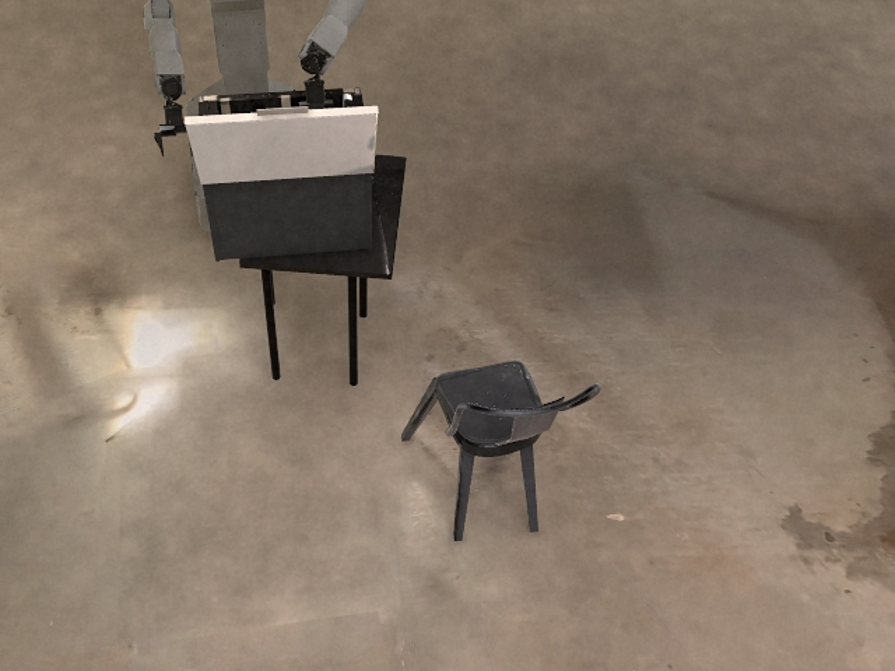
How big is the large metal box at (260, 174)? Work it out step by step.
Real span ≈ 49.9 cm
Edge pixels: (200, 179), (374, 166)
Span in the image = √((374 − 200)² + (179 − 166)²) = 174 px
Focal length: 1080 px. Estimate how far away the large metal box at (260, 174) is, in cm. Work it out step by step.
Distance from the camera = focal length × real span ÷ span in the image = 1080 × 49.9 ÷ 174 = 309.7 cm
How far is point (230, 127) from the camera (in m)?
2.81
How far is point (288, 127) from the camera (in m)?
2.85
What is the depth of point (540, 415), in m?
3.09
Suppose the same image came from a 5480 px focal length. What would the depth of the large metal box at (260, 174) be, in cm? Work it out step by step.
Distance from the camera = focal length × real span ÷ span in the image = 5480 × 49.9 ÷ 174 = 1571.6 cm
